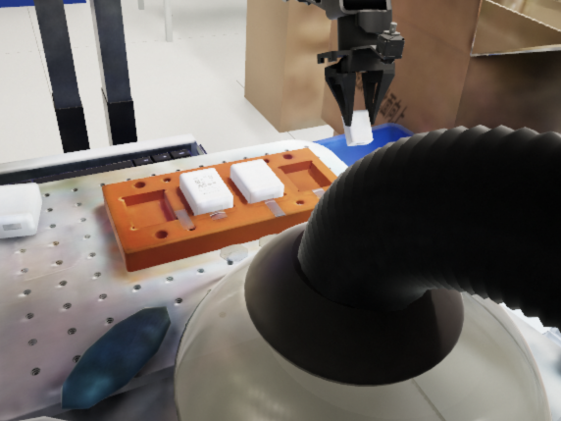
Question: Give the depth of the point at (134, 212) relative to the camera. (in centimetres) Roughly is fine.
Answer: 44

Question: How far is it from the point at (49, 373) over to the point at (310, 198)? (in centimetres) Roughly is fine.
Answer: 25

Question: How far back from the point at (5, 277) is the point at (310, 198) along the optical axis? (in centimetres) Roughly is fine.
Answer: 8

